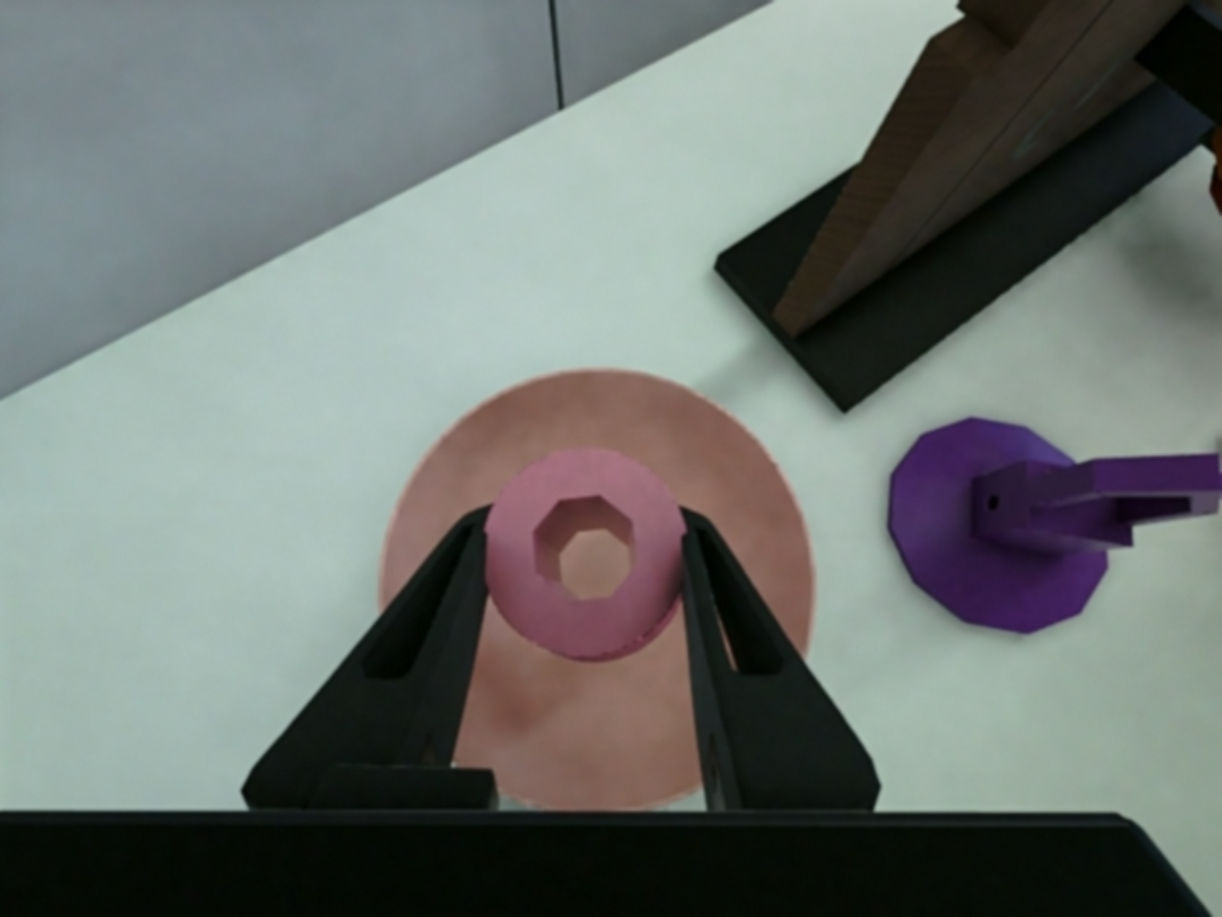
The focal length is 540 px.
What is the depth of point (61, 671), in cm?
23.7
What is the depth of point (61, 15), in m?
0.179
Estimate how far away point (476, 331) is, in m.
0.282
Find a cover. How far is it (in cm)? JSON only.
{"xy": [1022, 524], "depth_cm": 21.0}
